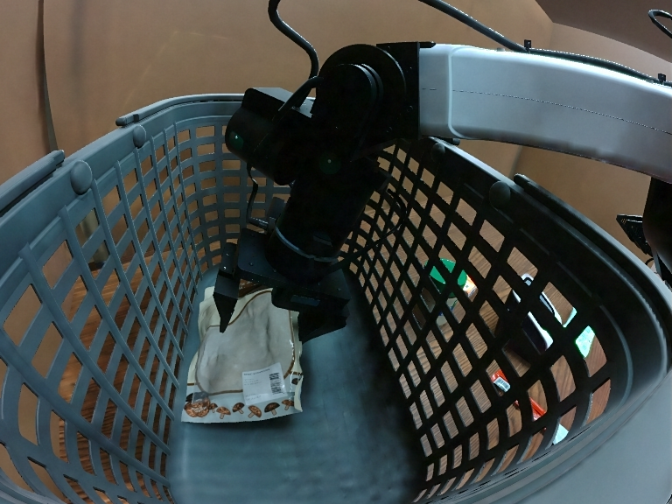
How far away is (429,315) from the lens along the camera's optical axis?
267mm

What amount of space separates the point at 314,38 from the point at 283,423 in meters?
0.570

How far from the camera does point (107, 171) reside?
0.521 feet

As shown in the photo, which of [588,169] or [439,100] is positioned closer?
[439,100]

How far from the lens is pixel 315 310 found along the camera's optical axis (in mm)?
259

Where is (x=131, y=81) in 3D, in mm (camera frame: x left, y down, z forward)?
(289, -241, 323)

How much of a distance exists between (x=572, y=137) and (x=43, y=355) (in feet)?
1.662

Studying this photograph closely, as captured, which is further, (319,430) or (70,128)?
(70,128)

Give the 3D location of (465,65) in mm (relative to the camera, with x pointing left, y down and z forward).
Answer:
(-68, -98, 131)

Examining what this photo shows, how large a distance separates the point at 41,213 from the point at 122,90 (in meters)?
0.350

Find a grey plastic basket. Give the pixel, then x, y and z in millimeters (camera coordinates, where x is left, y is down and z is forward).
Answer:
[348, 403], at (-13, 158, 295)

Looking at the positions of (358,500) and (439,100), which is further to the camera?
(358,500)

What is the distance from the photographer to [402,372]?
298mm

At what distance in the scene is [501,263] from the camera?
184 millimetres

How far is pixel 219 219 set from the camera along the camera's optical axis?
401mm

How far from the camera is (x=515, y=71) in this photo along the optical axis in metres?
0.122

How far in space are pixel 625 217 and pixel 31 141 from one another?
112.4 cm

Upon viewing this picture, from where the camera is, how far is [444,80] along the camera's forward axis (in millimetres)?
137
